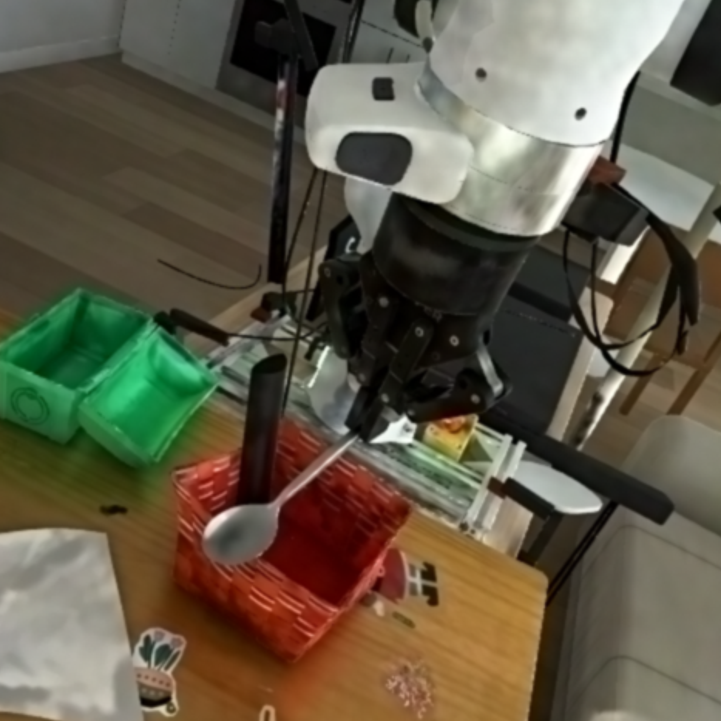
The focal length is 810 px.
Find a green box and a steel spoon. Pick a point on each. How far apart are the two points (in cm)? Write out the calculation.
Green box: pixel (64, 369), depth ≈ 74.0 cm
Steel spoon: pixel (246, 541), depth ≈ 46.8 cm
Offset across the image ≈ 23.1 cm
Depth offset = 74.0 − 46.8 = 27.2 cm
Straight-line distance = √(offset across the image² + depth offset²) = √(23.1² + 27.2²) = 35.7 cm
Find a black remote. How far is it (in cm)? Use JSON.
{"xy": [267, 419], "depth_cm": 59.5}
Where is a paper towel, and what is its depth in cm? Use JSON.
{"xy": [27, 593], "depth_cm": 54.4}
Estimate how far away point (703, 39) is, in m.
0.37
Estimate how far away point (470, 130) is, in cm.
33.3
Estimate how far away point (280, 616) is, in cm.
55.5
